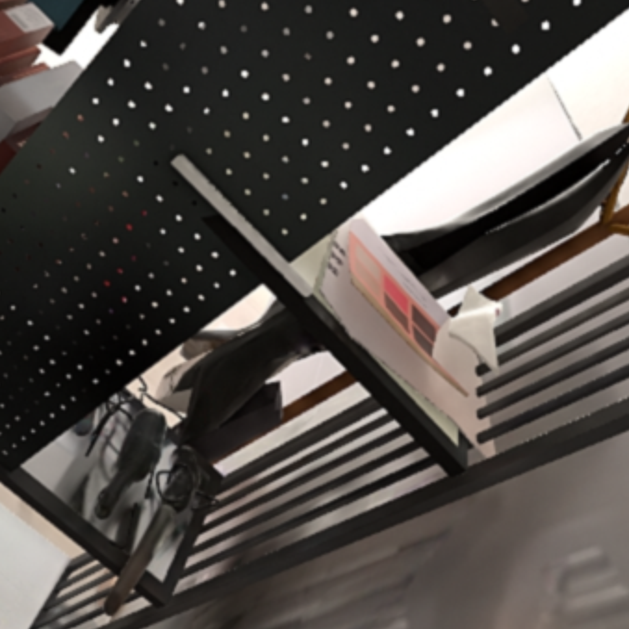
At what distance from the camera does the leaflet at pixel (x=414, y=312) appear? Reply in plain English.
Close to 0.895 meters.
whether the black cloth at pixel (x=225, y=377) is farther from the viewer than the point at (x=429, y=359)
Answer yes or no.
Yes.
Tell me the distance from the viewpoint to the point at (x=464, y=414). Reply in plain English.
0.873 meters, roughly.
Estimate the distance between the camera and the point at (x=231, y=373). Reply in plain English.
The depth is 1.252 meters.
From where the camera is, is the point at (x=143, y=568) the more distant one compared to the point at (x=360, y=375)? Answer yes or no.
Yes.
